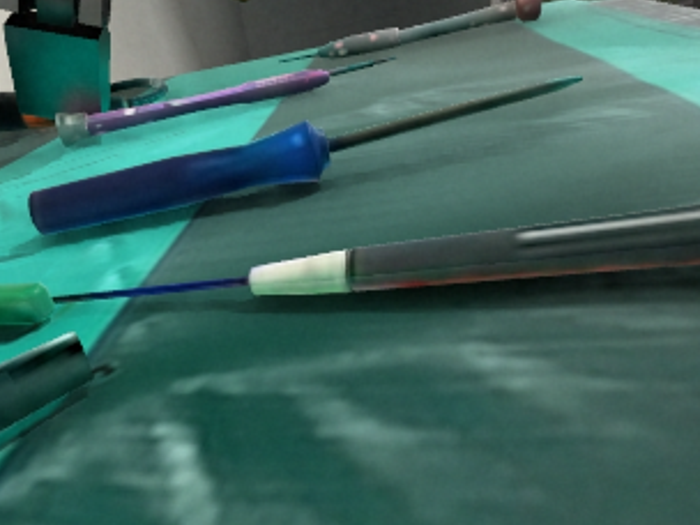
Tell me if the blue handled screwdriver at pixel 102,203 is nearer to the camera than 7 cm.
(1) Yes
(2) No
(2) No
Report the depth value at point 487,14.
(1) 28 cm
(2) 57 cm
(3) 40 cm
(1) 28 cm
Which is nearer in depth, point 86,371 or point 72,51?
(1) point 86,371
(2) point 72,51
(1) point 86,371
What's the straight distance from the blue handled screwdriver at pixel 102,203 over to point 521,277?
(1) 8 cm
(2) 14 cm
(1) 8 cm
the camera and point 335,286 less than 10 cm apart?
(1) No
(2) Yes
(2) Yes
Does point 521,277 fall at a range of less than 11 cm from the camera?
(1) No
(2) Yes
(2) Yes
checking depth order, point 33,84 or point 406,284 nearer the camera?
(1) point 33,84
(2) point 406,284
(2) point 406,284
Point 72,51 and point 335,286: distance?
(1) 8 cm
(2) 31 cm
(3) 60 cm
(4) 16 cm
(4) 16 cm
